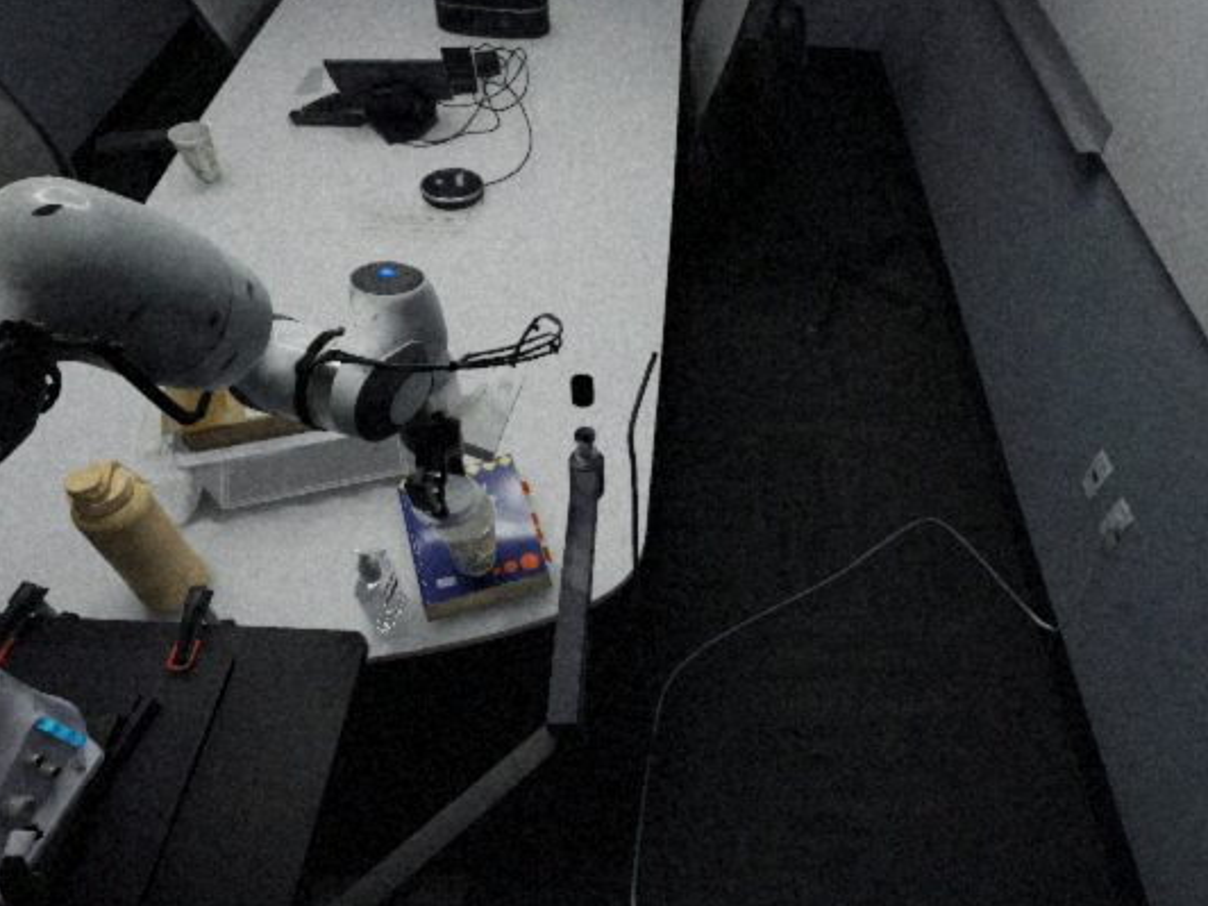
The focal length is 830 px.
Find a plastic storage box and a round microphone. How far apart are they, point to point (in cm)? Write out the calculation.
Plastic storage box: pixel (241, 477), depth ≈ 126.1 cm
Round microphone: pixel (453, 194), depth ≈ 182.3 cm
Difference across the image ≈ 65.5 cm
Depth difference = 182.3 - 126.1 = 56.2 cm
Straight-line distance = √(difference across the image² + depth difference²) = √(65.5² + 56.2²) = 86.3 cm
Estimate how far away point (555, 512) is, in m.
1.342
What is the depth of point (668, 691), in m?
1.950
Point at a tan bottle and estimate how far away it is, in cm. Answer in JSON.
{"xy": [126, 541], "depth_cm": 105.8}
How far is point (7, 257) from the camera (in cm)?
45.4
